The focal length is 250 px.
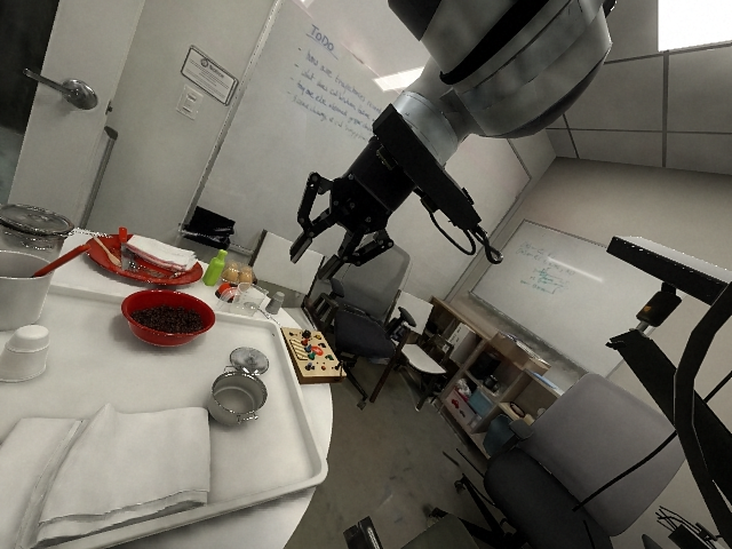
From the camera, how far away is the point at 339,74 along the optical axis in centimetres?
138.2

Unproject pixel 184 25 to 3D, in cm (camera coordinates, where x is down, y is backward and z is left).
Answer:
(-104.7, -105.9, 76.3)

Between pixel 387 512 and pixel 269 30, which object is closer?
pixel 269 30

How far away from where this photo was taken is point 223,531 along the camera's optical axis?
0.330m

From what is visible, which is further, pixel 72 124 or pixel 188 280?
pixel 72 124

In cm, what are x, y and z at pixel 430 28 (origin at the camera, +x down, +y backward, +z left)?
(-17.3, -17.7, -4.5)

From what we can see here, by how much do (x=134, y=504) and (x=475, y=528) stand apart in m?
1.672

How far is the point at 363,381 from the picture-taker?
6.904 ft

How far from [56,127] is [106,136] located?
6.61 inches

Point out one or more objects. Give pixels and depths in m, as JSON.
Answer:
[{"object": "silver pot", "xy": [238, 397], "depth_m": 0.501}, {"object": "office chair", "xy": [386, 280], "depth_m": 1.948}, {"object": "red bowl", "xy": [208, 316], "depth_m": 0.590}, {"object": "red plate", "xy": [185, 279], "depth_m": 0.721}, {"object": "white folded cloth", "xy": [112, 469], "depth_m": 0.303}, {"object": "clear measuring cup", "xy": [245, 303], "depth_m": 0.703}]

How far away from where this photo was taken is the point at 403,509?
51.50 inches

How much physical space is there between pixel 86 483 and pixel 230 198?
140.2 cm

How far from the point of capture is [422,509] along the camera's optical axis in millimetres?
1369

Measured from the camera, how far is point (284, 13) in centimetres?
116.9

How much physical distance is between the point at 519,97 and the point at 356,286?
1718 mm

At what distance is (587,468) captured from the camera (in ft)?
4.181

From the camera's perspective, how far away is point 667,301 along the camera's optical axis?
348 mm

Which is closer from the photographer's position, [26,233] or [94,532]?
[94,532]
